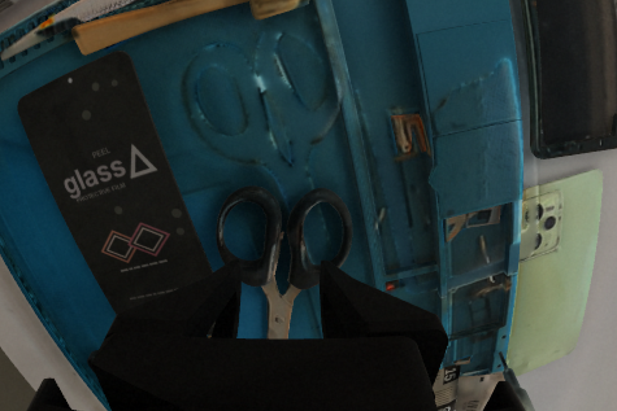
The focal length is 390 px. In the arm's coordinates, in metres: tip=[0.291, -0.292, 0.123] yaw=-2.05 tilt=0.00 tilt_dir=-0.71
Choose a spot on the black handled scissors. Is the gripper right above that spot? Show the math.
Black handled scissors: pixel (268, 263)
Spot straight below the gripper: (281, 229)
Offset right in the image ≈ -0.006 m
Offset up in the image ≈ -0.015 m
Image right, in the arm's axes = (cos(yaw), sin(yaw)) = (cos(-2.05), sin(-2.05)) = (-0.461, -0.887)
Image up, in the arm's axes = (-sin(yaw), cos(yaw)) = (0.887, -0.461)
Move = offset right × image right + offset up × image up = -0.006 × (-0.461, -0.887) + (-0.015) × (0.887, -0.461) = (-0.011, 0.012) m
Goal = tip + move = (0.291, -0.292) + (-0.011, 0.012) = (0.280, -0.280) m
Length of the move = √((-0.011)² + 0.012²) = 0.016 m
Lined up (within 0.02 m)? 0.016 < 0.02, so yes
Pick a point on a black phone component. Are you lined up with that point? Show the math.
Black phone component: pixel (574, 12)
Spot straight below the gripper: (281, 229)
Offset right in the image ≈ 0.149 m
Offset up in the image ≈ 0.123 m
Image right, in the arm's axes = (cos(yaw), sin(yaw)) = (cos(-2.05), sin(-2.05)) = (-0.461, -0.887)
Image up, in the arm's axes = (-sin(yaw), cos(yaw)) = (0.887, -0.461)
Move = offset right × image right + offset up × image up = 0.149 × (-0.461, -0.887) + 0.123 × (0.887, -0.461) = (0.040, -0.189) m
Goal = tip + move = (0.291, -0.292) + (0.040, -0.189) = (0.331, -0.481) m
Length of the move = √(0.040² + (-0.189)²) = 0.193 m
Lined up (within 0.02 m)? 0.193 ≥ 0.02, so no
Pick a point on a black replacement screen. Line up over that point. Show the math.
Black replacement screen: pixel (153, 258)
Spot straight below the gripper: (281, 229)
Offset right in the image ≈ -0.068 m
Offset up in the image ≈ -0.017 m
Image right, in the arm's axes = (cos(yaw), sin(yaw)) = (cos(-2.05), sin(-2.05)) = (-0.461, -0.887)
Image up, in the arm's axes = (-sin(yaw), cos(yaw)) = (0.887, -0.461)
Move = offset right × image right + offset up × image up = -0.068 × (-0.461, -0.887) + (-0.017) × (0.887, -0.461) = (0.016, 0.068) m
Goal = tip + move = (0.291, -0.292) + (0.016, 0.068) = (0.307, -0.224) m
Length of the move = √(0.016² + 0.068²) = 0.070 m
Lined up to begin with (within 0.02 m)? 0.070 ≥ 0.02, so no
